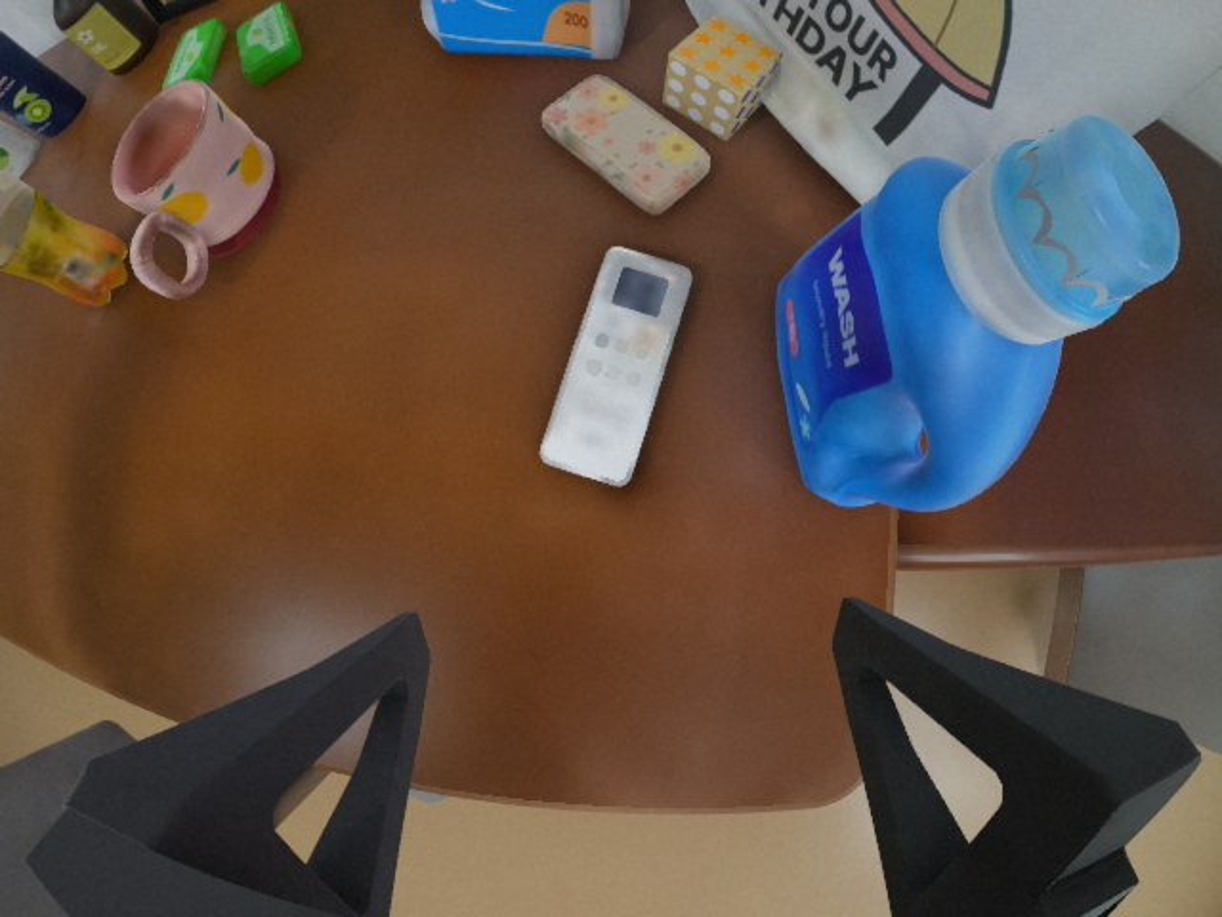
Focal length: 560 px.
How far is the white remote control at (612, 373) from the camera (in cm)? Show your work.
True size ≈ 13.5 cm
Endpoints: (581, 475), (650, 256)
Size in pixels = √((650 - 581)² + (475 - 256)²) = 230 px
Depth = focal length · true size / size in pixels = 560 · 13.5 / 230 = 32.9 cm
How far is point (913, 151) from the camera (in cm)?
25.4
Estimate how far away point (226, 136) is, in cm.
26.2
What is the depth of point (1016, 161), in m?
0.11
